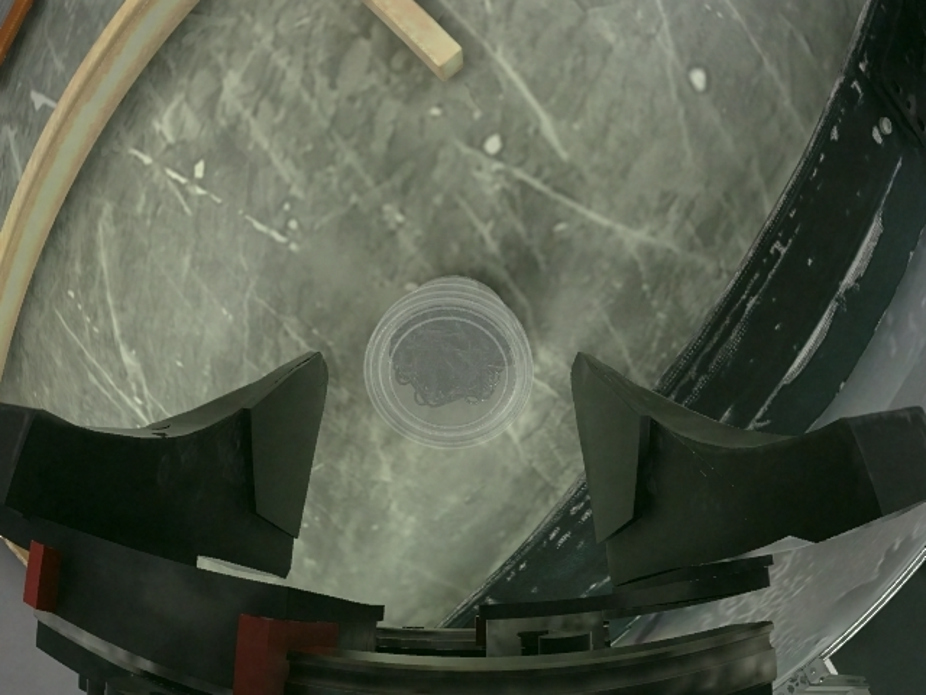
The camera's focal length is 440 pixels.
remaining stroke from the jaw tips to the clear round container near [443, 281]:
4.2 cm
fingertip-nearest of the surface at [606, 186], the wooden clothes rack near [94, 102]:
the surface at [606, 186]
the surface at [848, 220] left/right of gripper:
right
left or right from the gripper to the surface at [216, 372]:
left
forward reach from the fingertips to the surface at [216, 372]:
2.8 cm
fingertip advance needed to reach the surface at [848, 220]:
7.9 cm
